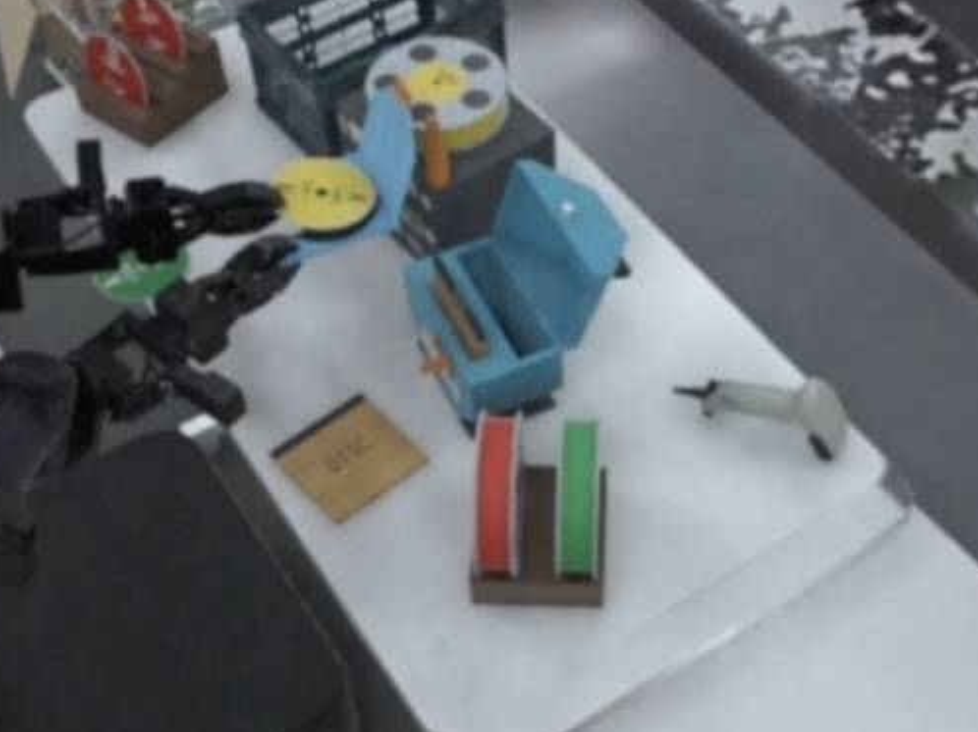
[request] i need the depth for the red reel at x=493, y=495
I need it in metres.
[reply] 1.38 m
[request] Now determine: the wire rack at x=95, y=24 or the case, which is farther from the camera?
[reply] the wire rack
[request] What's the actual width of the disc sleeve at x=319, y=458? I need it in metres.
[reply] 0.13 m
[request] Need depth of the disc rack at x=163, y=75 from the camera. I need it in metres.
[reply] 1.91 m
